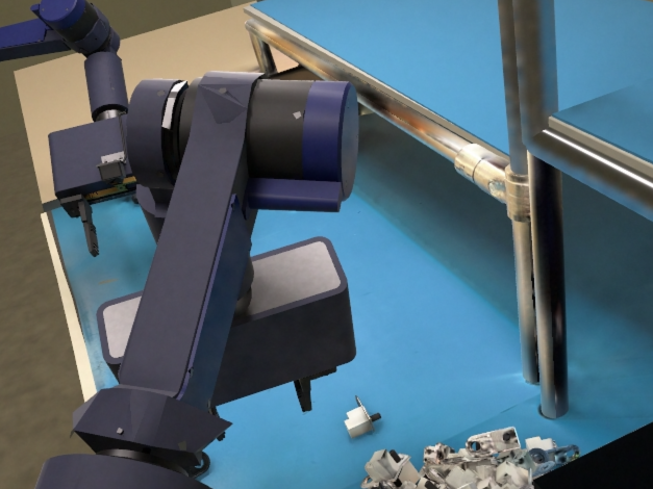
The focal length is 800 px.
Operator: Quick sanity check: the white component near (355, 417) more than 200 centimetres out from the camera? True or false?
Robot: false
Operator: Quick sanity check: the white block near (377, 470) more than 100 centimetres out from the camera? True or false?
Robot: false
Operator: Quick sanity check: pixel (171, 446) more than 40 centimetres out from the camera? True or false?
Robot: false
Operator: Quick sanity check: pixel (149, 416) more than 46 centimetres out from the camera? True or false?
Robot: false
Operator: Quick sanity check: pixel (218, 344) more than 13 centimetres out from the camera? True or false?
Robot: true
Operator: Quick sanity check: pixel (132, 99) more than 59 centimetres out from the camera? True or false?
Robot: false
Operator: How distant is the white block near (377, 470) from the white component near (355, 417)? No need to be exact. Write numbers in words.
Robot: nine centimetres
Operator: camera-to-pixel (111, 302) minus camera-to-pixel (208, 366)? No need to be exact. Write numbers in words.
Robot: eighteen centimetres
